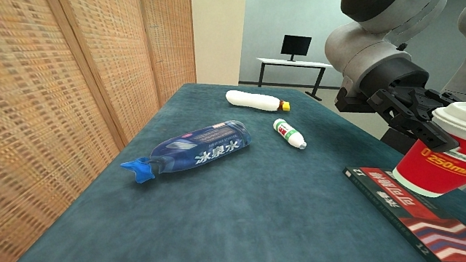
open gripper how much for the blue plastic bottle at [174, 157]?
Approx. 0.069 meters
Longest visible extent of the blue plastic bottle at [174, 157]?
Approx. 0.206 meters
Could you tell me how far apart the red cup at [430, 166] and the blue plastic bottle at [174, 157] really are?
Approx. 0.379 meters
